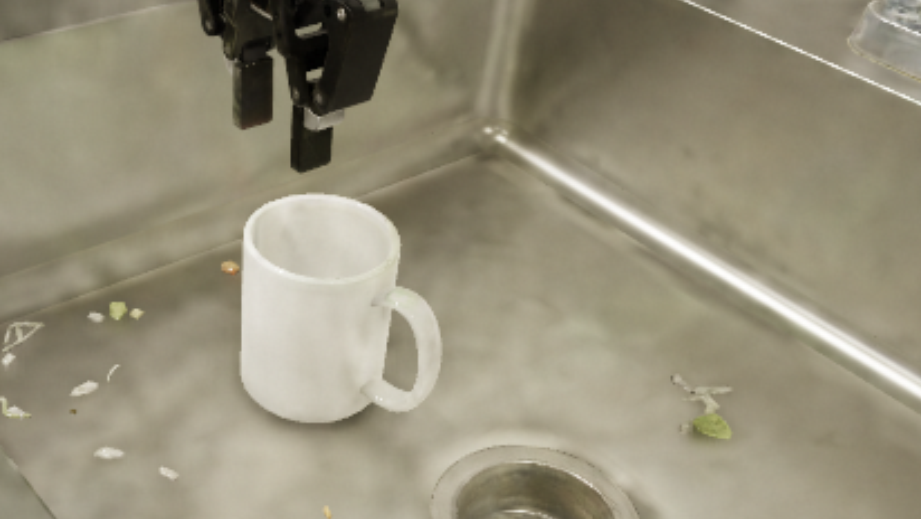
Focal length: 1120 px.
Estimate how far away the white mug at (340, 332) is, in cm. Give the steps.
True span ≈ 12.4 cm
Edges: (340, 197), (340, 417)
Apparent span = 417 − 197 = 220 px
Depth = focal length × true span ÷ apparent span = 1120 × 12.4 ÷ 220 = 63.1 cm
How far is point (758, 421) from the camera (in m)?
0.660
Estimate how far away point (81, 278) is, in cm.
71.2
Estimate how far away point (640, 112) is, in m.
0.780
